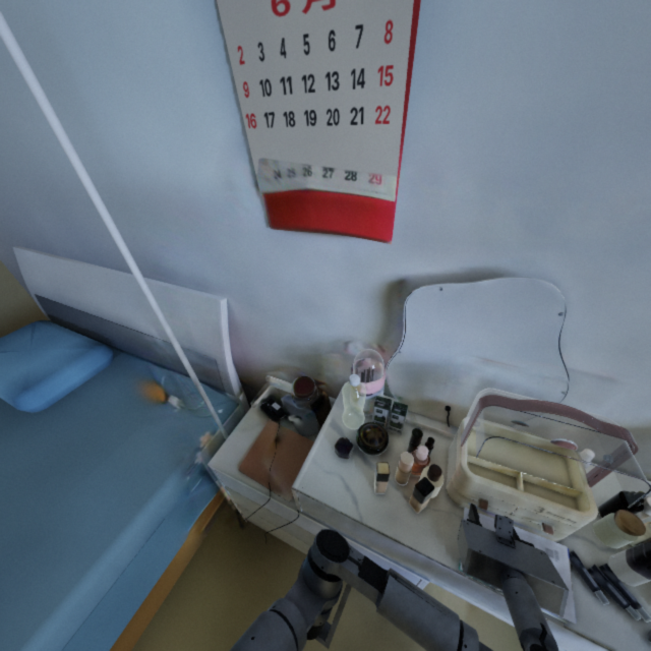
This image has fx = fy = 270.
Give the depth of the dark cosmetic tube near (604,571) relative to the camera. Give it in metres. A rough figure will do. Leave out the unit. 0.59
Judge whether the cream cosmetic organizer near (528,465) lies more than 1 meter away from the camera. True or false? False.
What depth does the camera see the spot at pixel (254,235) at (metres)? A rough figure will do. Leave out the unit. 0.83
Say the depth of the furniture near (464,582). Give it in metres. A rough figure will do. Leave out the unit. 0.62
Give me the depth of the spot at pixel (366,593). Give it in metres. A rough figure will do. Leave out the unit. 0.38
